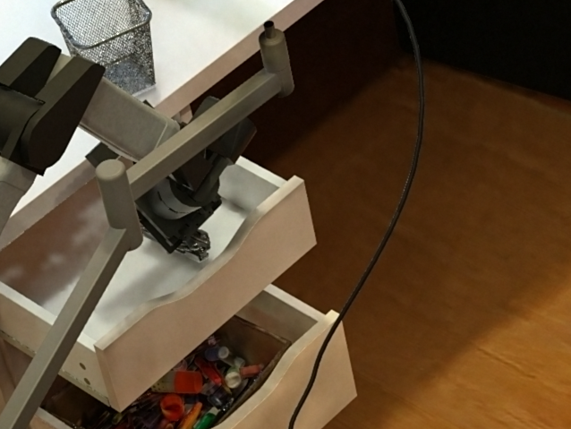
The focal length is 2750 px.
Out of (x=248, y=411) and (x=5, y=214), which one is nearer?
(x=5, y=214)

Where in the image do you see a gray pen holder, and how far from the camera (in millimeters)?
(122, 69), 3160 millimeters

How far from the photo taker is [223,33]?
326.2 centimetres

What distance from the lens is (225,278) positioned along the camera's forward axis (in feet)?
10.153

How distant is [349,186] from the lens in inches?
162.40

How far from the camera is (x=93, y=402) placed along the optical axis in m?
3.346

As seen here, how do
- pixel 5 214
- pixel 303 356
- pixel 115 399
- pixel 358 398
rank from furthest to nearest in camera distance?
pixel 358 398
pixel 303 356
pixel 115 399
pixel 5 214

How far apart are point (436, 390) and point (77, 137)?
842 millimetres

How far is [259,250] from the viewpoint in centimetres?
312.0

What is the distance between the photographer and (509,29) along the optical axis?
413.6cm

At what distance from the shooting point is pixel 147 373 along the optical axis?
3.058 meters

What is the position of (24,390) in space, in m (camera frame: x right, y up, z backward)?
(-0.227, -0.153, -2.397)

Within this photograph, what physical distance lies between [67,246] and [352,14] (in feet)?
4.208

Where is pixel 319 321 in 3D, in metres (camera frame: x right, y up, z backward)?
(0.041, -0.126, -3.259)

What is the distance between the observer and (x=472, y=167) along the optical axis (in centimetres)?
411.3

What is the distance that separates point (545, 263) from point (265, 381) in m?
0.801

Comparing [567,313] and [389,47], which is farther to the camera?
[389,47]

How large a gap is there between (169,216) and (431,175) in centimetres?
110.9
